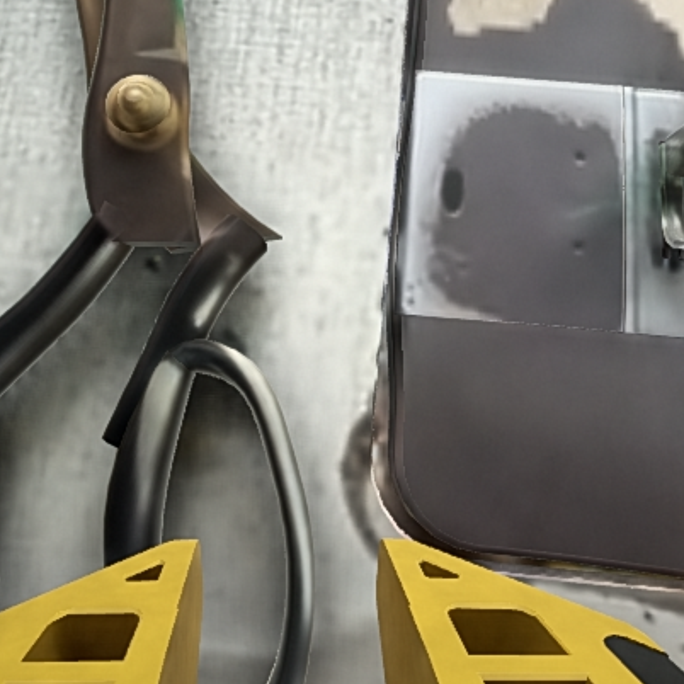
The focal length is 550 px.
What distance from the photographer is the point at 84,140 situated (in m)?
0.114

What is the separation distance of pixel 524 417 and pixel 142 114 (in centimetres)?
11.0

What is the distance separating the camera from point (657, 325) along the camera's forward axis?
13.9 cm

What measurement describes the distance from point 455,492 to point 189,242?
8.1 centimetres

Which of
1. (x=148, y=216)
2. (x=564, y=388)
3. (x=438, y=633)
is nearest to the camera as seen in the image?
(x=438, y=633)

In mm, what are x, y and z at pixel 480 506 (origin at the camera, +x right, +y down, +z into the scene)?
(30, 36, 131)

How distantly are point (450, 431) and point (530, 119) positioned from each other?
80 millimetres

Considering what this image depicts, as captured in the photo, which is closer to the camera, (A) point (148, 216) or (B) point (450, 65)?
(A) point (148, 216)

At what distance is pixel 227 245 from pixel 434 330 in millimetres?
53

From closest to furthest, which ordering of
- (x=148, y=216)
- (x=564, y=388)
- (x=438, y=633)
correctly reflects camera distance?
(x=438, y=633)
(x=148, y=216)
(x=564, y=388)

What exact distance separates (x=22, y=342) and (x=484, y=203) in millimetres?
111

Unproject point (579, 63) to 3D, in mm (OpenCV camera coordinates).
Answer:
(60, -72, 146)

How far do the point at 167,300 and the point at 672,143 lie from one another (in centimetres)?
12.3

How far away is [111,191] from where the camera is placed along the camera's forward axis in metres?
0.114

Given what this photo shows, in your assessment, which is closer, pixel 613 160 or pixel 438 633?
pixel 438 633

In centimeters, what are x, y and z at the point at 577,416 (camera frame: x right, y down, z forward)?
(5.3, 1.6, 13.5)

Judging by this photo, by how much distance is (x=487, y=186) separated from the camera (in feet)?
0.457

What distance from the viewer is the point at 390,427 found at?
0.449 feet

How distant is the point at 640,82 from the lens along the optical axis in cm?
14.7

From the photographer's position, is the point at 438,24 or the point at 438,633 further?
the point at 438,24

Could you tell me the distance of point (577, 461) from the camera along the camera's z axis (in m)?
0.134

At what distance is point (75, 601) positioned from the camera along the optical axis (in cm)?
6.7

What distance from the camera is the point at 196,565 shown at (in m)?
0.085
